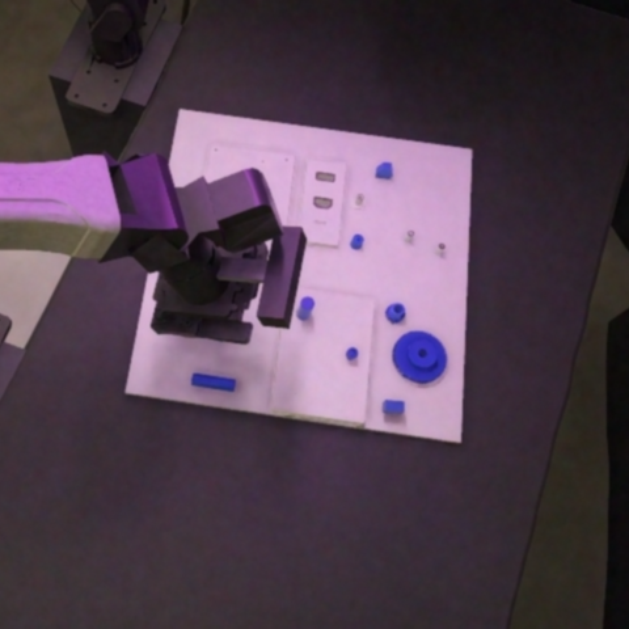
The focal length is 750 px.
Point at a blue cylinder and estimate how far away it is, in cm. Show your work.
Pixel: (223, 385)
Edge pixels: (191, 378), (235, 385)
Apparent span = √((235 - 191)² + (385 - 378)²) = 45 px
Real span ≈ 5.1 cm
Distance from the camera = focal length × real span / apparent span = 750 × 5.1 / 45 = 85.0 cm
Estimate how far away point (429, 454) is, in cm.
84.3
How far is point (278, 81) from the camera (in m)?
1.004
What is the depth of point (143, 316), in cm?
88.3
